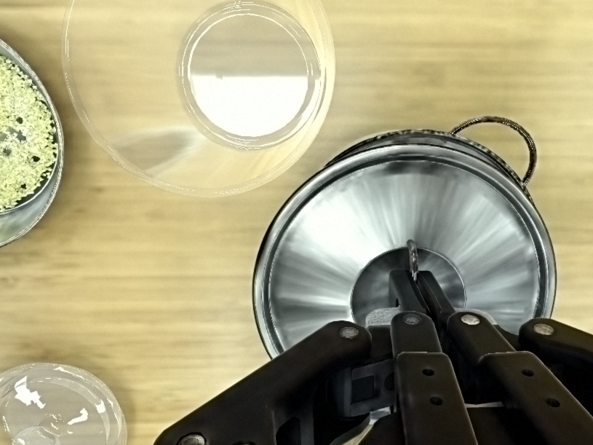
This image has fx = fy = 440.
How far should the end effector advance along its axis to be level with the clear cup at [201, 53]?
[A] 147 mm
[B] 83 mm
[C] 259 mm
[B] 83 mm
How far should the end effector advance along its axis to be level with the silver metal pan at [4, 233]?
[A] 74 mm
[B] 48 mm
[A] 74 mm
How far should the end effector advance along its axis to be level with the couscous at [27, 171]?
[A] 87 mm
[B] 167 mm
[A] 87 mm
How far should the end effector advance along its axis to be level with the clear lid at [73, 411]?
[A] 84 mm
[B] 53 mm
[A] 84 mm
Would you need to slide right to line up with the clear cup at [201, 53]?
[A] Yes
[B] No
[B] No
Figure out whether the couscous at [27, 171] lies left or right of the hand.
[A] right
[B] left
[B] left
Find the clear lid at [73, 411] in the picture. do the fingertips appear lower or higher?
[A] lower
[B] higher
[B] higher
